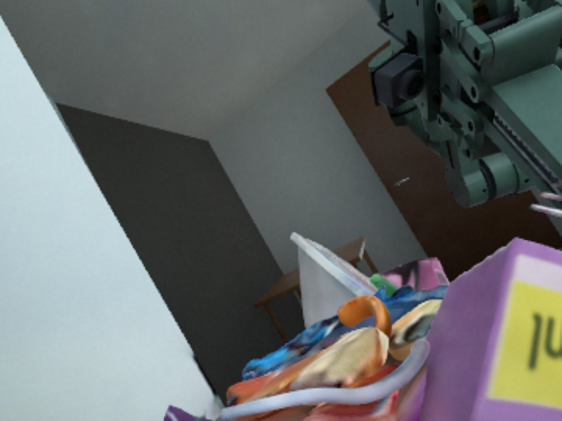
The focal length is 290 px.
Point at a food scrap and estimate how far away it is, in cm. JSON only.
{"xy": [325, 367], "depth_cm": 11.4}
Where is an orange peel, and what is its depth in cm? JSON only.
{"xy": [364, 303], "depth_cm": 16.5}
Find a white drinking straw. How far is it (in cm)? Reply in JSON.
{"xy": [359, 398], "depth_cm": 8.4}
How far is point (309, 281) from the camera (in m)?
0.345
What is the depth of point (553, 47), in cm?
12.6
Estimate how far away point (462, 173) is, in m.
0.391
